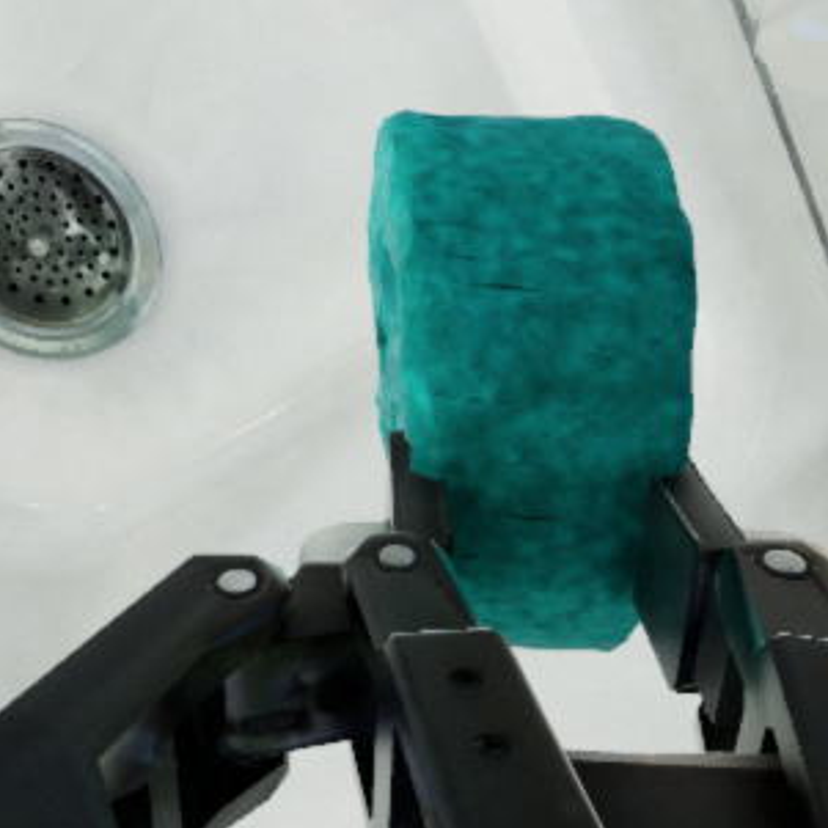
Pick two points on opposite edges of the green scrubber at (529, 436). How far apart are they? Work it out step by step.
True size ≈ 8.3 cm
Endpoints: (526, 648), (534, 115)
Size in the image = √((534 - 526)² + (648 - 115)²) = 533 px
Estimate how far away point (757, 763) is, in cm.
9.8
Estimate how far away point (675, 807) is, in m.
0.092
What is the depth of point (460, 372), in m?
0.148
